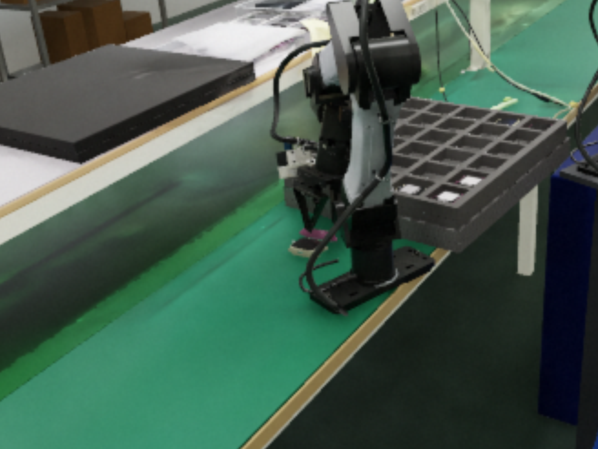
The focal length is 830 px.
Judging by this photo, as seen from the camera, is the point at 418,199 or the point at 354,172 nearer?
the point at 354,172

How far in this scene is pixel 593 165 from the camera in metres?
1.485

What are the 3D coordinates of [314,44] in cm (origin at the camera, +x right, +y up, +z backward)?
(2.3, 26.6, -123.3)

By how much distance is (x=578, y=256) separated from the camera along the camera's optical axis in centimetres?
181.2

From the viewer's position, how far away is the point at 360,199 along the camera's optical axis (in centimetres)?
112.0

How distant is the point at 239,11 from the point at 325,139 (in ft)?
2.085

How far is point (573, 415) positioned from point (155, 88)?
1317mm

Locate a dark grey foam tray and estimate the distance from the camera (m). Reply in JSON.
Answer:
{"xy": [438, 234], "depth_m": 1.323}

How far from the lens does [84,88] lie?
4.348 ft

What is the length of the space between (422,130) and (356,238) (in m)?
0.477

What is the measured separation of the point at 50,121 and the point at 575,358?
132.3 cm

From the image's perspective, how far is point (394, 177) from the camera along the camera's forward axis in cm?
140.7

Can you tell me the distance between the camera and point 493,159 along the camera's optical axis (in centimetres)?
145.3

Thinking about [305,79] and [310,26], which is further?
[310,26]

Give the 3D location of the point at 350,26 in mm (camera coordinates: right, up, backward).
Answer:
(63, 239, -1007)

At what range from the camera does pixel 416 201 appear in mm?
1330

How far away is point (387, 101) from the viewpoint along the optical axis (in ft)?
3.381

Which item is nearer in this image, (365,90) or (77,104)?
(365,90)
